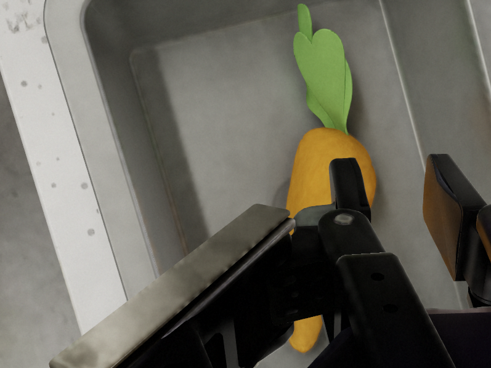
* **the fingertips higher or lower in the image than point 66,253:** higher
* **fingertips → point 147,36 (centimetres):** 17
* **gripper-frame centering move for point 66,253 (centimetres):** left by 12, down by 5
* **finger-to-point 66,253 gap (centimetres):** 13
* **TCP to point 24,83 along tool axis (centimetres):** 6
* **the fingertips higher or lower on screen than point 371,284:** higher
